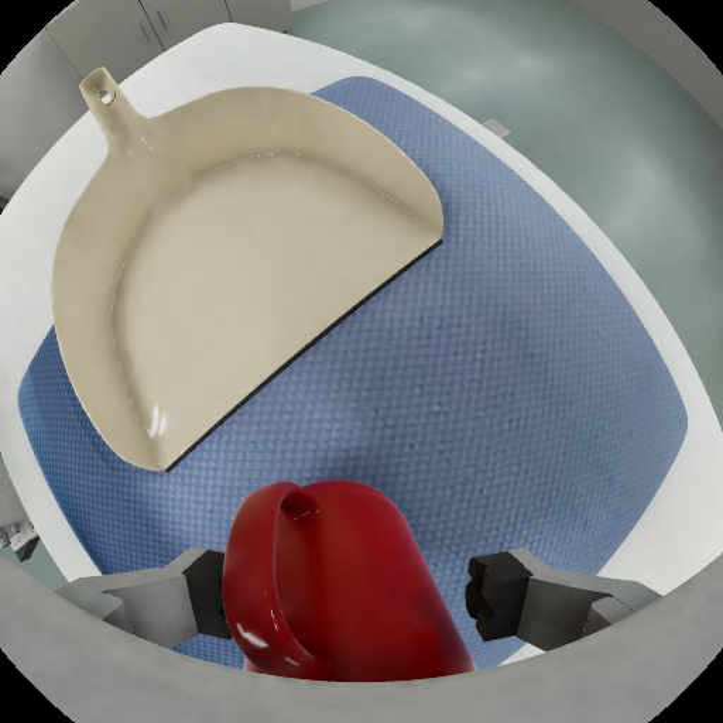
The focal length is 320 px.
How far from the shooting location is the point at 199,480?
0.156 m

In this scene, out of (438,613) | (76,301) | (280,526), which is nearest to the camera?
(438,613)

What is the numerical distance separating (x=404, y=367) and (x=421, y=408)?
23 mm

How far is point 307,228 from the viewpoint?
17.2 cm

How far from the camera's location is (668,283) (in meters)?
0.961

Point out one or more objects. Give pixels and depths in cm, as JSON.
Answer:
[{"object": "beige dustpan", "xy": [243, 281], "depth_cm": 16.7}]

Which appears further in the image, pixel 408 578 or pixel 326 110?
pixel 326 110

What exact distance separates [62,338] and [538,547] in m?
0.308

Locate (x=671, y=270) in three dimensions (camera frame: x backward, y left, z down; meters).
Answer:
(-0.971, -1.502, -0.442)

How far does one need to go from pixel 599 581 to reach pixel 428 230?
179 mm

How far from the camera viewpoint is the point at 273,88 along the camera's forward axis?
0.439ft

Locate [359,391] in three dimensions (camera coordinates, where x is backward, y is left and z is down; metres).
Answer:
(-0.163, 0.001, 0.016)

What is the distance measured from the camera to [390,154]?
0.151 meters

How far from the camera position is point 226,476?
0.157m

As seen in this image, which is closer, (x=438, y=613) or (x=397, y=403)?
(x=438, y=613)

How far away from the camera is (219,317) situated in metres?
0.165

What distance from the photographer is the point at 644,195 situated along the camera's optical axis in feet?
3.377

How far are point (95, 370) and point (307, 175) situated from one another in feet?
0.589
